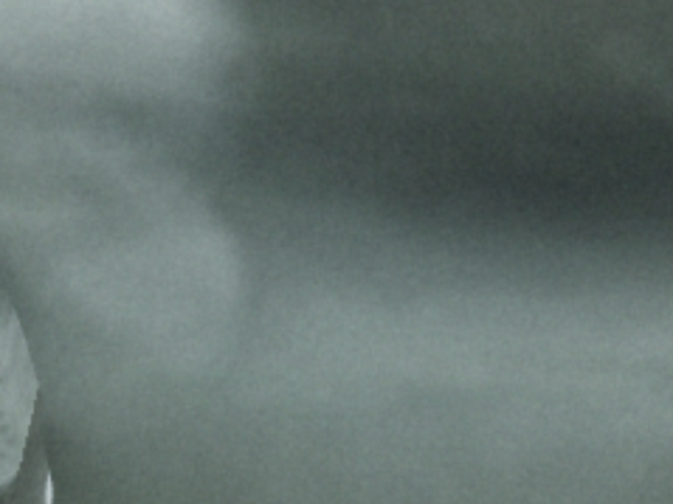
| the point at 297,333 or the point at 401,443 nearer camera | point at 297,333 |
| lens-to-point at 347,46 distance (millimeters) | 68 |
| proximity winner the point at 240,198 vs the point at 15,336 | point at 240,198 |
